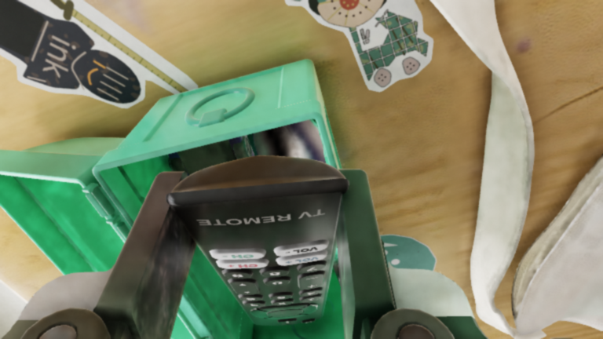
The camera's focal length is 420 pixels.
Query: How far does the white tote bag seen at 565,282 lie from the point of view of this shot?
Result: ~8.9 in
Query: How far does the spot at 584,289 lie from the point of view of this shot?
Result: ~9.5 in
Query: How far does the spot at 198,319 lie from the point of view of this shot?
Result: ~6.9 in
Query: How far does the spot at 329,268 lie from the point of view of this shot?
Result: ~5.2 in
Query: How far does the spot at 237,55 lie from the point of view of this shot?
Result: ~6.7 in
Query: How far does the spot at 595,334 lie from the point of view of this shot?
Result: ~11.1 in
